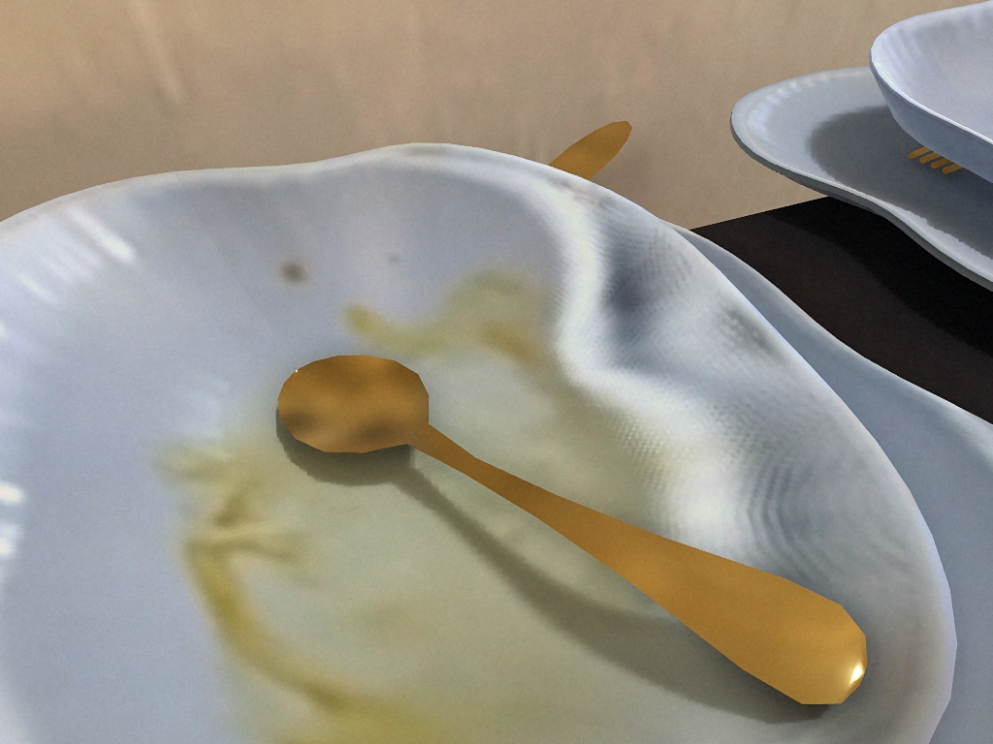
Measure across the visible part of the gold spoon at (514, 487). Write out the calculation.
Real span ~ 13.8 cm
Edge pixels: (293, 372), (864, 671)
Apparent span = sqrt((864 - 293)**2 + (671 - 372)**2) = 645 px
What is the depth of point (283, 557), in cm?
13.0
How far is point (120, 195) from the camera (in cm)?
16.4
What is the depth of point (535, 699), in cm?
10.6
